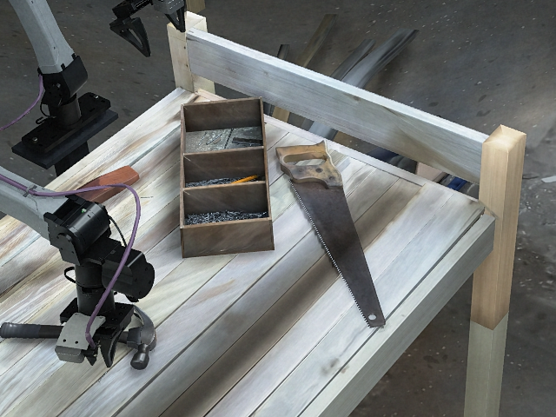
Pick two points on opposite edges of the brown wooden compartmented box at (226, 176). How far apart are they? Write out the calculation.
True size ~ 16.5 cm
Endpoints: (179, 180), (268, 173)
Size in the image = sqrt((268 - 179)**2 + (180 - 173)**2) = 89 px
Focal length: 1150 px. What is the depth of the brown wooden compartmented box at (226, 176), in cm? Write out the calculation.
Distance = focal length * true size / size in the image = 1150 * 16.5 / 89 = 213.2 cm
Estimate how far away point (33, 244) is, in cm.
213.0
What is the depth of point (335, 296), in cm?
197.3
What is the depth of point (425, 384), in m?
3.398
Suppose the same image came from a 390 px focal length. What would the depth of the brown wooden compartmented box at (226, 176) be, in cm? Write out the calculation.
Distance = focal length * true size / size in the image = 390 * 16.5 / 89 = 72.3 cm
